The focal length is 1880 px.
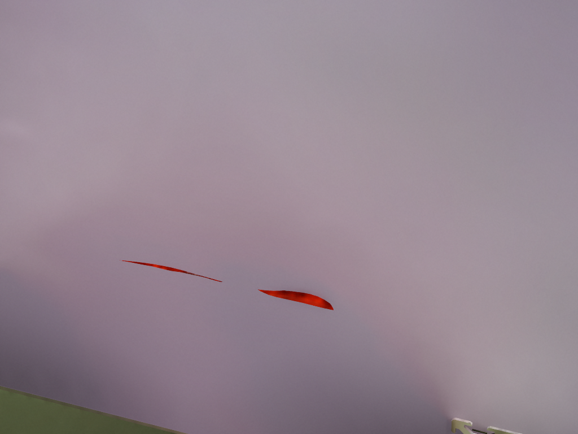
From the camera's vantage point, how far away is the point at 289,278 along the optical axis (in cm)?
95.5

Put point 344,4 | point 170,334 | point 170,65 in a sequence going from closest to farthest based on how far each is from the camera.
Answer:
point 344,4
point 170,65
point 170,334

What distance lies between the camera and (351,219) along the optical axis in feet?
2.985

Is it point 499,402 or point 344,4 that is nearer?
point 344,4

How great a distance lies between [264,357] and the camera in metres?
1.005

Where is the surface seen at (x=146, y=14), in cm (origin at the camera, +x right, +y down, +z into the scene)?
(-6.5, -9.3, 86.3)

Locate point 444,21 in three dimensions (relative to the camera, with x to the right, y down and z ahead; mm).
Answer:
(67, -84, 807)

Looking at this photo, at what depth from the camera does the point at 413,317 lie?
3.094ft

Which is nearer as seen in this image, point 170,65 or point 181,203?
point 170,65

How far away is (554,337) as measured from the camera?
0.918 m

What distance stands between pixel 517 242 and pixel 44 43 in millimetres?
244

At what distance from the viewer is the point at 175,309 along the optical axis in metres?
1.003

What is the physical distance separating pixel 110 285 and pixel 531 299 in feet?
0.775

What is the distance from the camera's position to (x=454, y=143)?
0.853 meters

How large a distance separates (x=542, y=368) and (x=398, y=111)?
168 mm

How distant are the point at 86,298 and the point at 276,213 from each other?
150mm

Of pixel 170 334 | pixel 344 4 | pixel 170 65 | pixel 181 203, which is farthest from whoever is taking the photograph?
pixel 170 334

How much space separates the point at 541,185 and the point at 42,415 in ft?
3.999

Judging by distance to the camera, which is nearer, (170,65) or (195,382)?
(170,65)

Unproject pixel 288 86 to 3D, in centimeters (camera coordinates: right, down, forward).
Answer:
(0.0, -6.0, 86.4)

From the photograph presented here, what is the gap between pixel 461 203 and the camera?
0.878 meters

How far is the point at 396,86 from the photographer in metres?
0.842

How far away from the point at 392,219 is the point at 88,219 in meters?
0.172
